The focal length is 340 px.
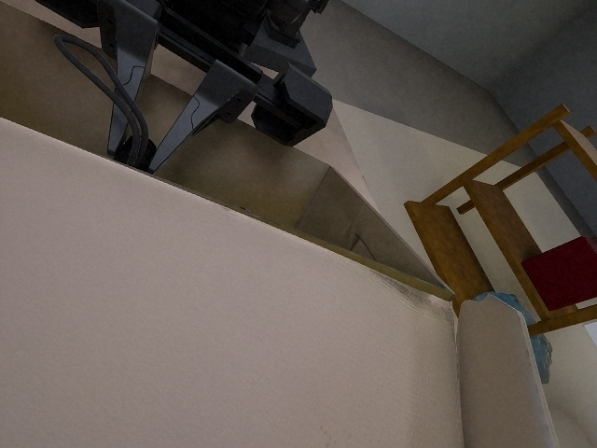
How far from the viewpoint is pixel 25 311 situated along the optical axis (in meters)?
0.078

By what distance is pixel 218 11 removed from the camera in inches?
7.58

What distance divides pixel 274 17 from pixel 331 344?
621 mm

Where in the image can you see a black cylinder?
(144, 148)

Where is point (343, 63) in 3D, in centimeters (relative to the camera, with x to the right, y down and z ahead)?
(25.9, -91.5, 193.1)

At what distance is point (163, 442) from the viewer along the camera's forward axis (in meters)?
0.083

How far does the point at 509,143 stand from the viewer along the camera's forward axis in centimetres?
126.5

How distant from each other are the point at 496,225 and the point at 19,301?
1511mm

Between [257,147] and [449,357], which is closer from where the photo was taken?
[449,357]

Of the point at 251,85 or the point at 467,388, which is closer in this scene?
the point at 467,388

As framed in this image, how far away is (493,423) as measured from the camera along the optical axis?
0.456ft

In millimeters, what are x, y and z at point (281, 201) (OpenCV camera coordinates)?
(-17, -22, 330)

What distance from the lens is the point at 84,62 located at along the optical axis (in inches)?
9.37

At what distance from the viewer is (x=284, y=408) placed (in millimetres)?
103

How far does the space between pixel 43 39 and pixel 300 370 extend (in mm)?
269

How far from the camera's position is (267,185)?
31.8 cm

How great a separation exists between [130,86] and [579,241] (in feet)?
4.590

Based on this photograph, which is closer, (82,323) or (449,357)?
(82,323)
